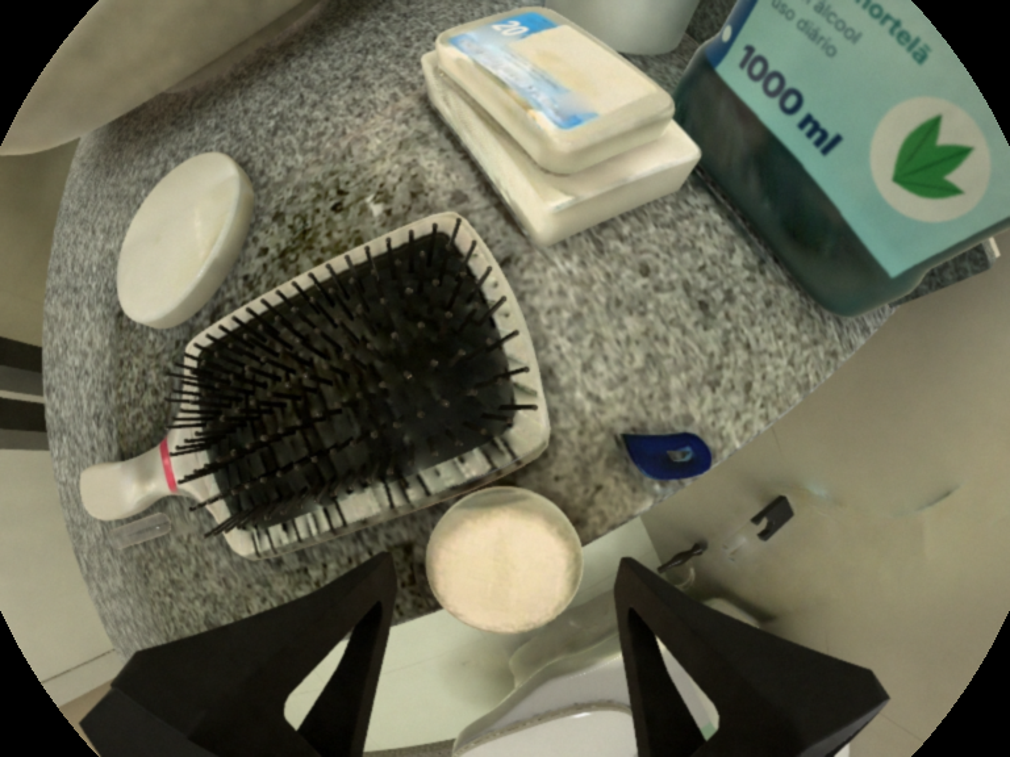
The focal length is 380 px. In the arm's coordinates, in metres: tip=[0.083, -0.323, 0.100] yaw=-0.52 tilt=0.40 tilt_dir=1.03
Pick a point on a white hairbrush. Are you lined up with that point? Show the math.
White hairbrush: at (270, 418)
Spot straight below the gripper: (506, 561)
Offset right in the image ≈ -0.070 m
Offset up in the image ≈ 0.042 m
Image right, in the arm's axes = (cos(yaw), sin(yaw)) = (cos(-0.52), sin(-0.52)) = (0.868, -0.497)
Image up, in the arm's axes = (-sin(yaw), cos(yaw)) = (0.497, 0.868)
Move = offset right · image right + offset up · image up = -0.070 · (0.868, -0.497) + 0.042 · (0.497, 0.868) = (-0.040, 0.071) m
Target = tip + move = (0.083, -0.323) + (-0.040, 0.071) = (0.043, -0.252) m
Distance to move = √((-0.040)² + 0.071²) = 0.081 m
Lined up (within 0.02 m)? 0.081 ≥ 0.02, so no
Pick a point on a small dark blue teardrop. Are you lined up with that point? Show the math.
Small dark blue teardrop: at (656, 455)
Spot straight below the gripper: (506, 561)
Offset right in the image ≈ 0.045 m
Offset up in the image ≈ 0.034 m
Image right, in the arm's axes = (cos(yaw), sin(yaw)) = (cos(-0.52), sin(-0.52)) = (0.868, -0.497)
Image up, in the arm's axes = (-sin(yaw), cos(yaw)) = (0.497, 0.868)
Move = offset right · image right + offset up · image up = 0.045 · (0.868, -0.497) + 0.034 · (0.497, 0.868) = (0.056, 0.007) m
Target = tip + move = (0.083, -0.323) + (0.056, 0.007) = (0.139, -0.316) m
Distance to move = √(0.056² + 0.007²) = 0.056 m
Lined up (within 0.02 m)? 0.056 ≥ 0.02, so no
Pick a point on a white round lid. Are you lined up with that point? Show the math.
White round lid: at (184, 274)
Spot straight below the gripper: (506, 561)
Offset right in the image ≈ -0.129 m
Offset up in the image ≈ 0.095 m
Image right, in the arm's axes = (cos(yaw), sin(yaw)) = (cos(-0.52), sin(-0.52)) = (0.868, -0.497)
Image up, in the arm's axes = (-sin(yaw), cos(yaw)) = (0.497, 0.868)
Move = offset right · image right + offset up · image up = -0.129 · (0.868, -0.497) + 0.095 · (0.497, 0.868) = (-0.065, 0.147) m
Target = tip + move = (0.083, -0.323) + (-0.065, 0.147) = (0.018, -0.176) m
Distance to move = √((-0.065)² + 0.147²) = 0.161 m
Lined up (within 0.02 m)? 0.161 ≥ 0.02, so no
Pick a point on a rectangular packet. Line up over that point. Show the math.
Rectangular packet: at (545, 57)
Spot straight below the gripper: (506, 561)
Offset right in the image ≈ 0.009 m
Offset up in the image ≈ 0.157 m
Image right, in the arm's axes = (cos(yaw), sin(yaw)) = (cos(-0.52), sin(-0.52)) = (0.868, -0.497)
Image up, in the arm's axes = (-sin(yaw), cos(yaw)) = (0.497, 0.868)
Move = offset right · image right + offset up · image up = 0.009 · (0.868, -0.497) + 0.157 · (0.497, 0.868) = (0.086, 0.132) m
Target = tip + move = (0.083, -0.323) + (0.086, 0.132) = (0.169, -0.191) m
Distance to move = √(0.086² + 0.132²) = 0.158 m
Lined up already (within 0.02 m)? 0.158 ≥ 0.02, so no
